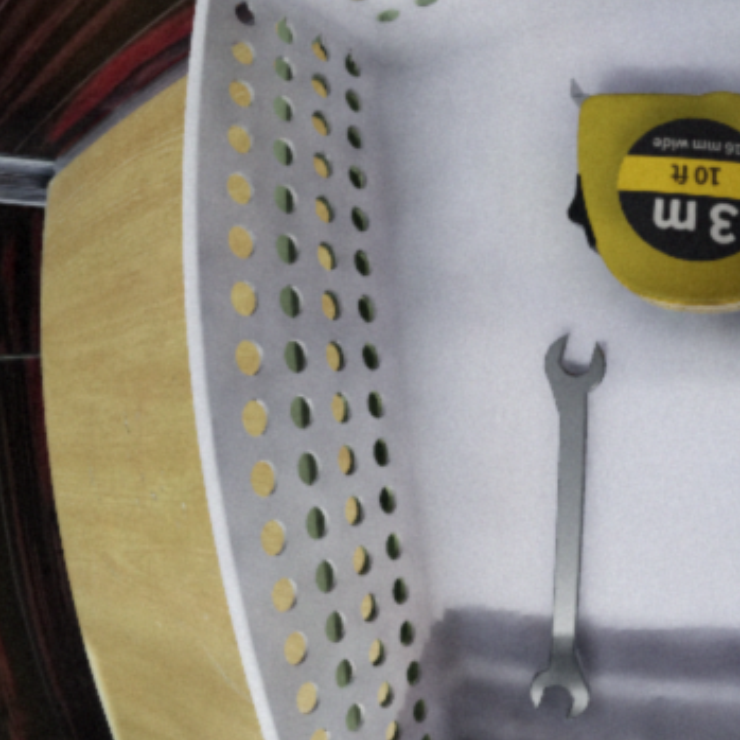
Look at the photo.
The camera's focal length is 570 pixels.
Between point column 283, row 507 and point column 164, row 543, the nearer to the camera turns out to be point column 283, row 507.
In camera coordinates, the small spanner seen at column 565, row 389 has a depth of 15.6 cm.
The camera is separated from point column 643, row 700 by 14.0 cm.
